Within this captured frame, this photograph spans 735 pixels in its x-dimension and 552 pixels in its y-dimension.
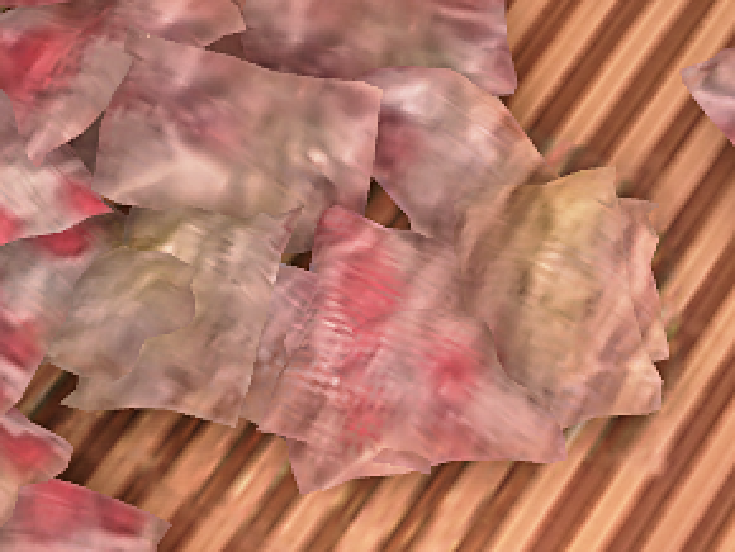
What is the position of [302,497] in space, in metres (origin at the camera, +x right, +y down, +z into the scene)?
(-0.010, 0.034, 0.414)

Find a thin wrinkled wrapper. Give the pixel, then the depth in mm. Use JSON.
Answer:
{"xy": [229, 125], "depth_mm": 429}

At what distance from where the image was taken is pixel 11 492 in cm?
40.3

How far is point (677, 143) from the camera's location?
1.476 feet

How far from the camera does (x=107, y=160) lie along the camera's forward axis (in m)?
0.428

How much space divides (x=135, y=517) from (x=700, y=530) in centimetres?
8.7

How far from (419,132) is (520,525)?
0.067m

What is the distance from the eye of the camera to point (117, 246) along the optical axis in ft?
1.413

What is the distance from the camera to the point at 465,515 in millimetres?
414

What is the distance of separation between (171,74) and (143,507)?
70 mm

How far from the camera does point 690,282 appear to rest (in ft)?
1.433

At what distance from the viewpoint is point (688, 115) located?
453mm

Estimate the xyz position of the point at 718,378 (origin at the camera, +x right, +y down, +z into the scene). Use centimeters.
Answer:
(5.5, 1.6, 42.9)

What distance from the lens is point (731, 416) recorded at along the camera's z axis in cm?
42.6
